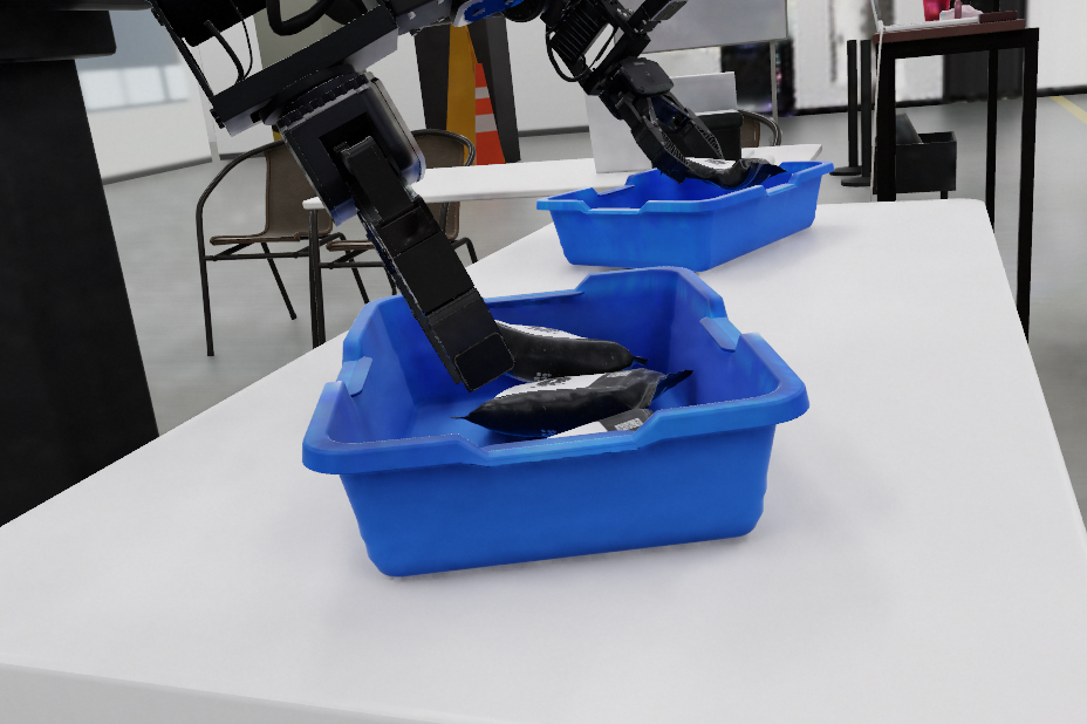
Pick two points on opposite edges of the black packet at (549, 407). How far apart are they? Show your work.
True span ≈ 13.8 cm
Edge pixels: (474, 423), (681, 381)
Span in pixels = √((681 − 474)² + (423 − 381)²) = 211 px
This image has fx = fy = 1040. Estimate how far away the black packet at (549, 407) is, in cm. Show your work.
Depth = focal length × true span / span in pixels = 1040 × 13.8 / 211 = 68.0 cm
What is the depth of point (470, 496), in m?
0.484
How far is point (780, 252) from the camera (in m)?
1.167
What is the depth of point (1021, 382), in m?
0.689
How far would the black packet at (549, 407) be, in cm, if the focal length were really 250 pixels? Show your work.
Depth = focal length × true span / span in pixels = 250 × 13.8 / 211 = 16.4 cm
